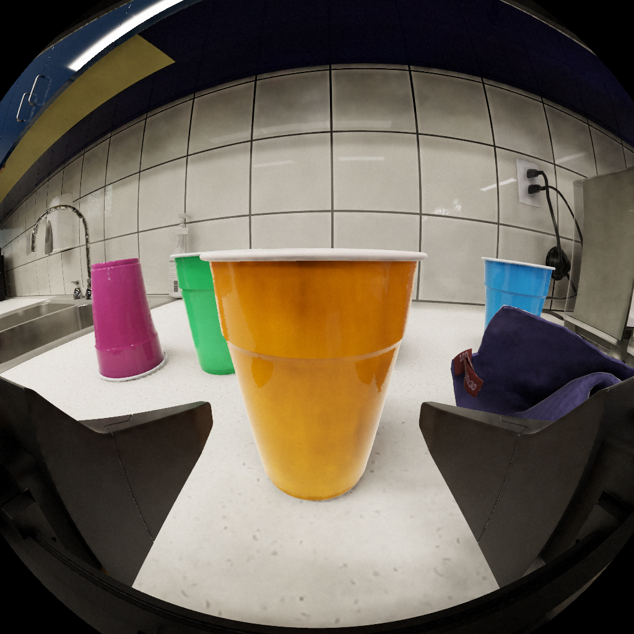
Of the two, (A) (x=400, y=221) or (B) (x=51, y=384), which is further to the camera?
(A) (x=400, y=221)

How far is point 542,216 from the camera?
1.522ft

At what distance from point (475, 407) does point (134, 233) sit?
928 millimetres

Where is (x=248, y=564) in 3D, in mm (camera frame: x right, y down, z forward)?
(-29, 104, 74)

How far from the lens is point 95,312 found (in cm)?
20.3

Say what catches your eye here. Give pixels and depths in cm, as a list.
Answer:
- wall socket [522, 193]: 45.8 cm
- faucet spout [41, 218]: 45.7 cm
- purple cup [124, 309]: 21.3 cm
- bundled power cord [553, 260]: 42.2 cm
- orange cup [348, 315]: 7.4 cm
- clear soap pump bottle [179, 248]: 59.3 cm

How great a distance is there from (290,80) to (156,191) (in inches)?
19.30

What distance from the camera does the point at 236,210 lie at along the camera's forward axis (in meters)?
0.602

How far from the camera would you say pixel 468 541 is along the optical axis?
76mm

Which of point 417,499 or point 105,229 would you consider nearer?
point 417,499

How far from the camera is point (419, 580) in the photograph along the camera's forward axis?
63mm

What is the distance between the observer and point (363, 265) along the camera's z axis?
0.070 m

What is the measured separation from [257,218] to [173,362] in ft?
1.453

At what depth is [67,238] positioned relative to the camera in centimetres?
70.5

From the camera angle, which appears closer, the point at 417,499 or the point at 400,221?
the point at 417,499

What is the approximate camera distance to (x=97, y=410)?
0.162 meters

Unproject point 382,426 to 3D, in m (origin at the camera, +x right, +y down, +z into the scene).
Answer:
(0.047, 0.078, 0.171)

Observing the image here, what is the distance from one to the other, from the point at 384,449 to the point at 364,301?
119 millimetres
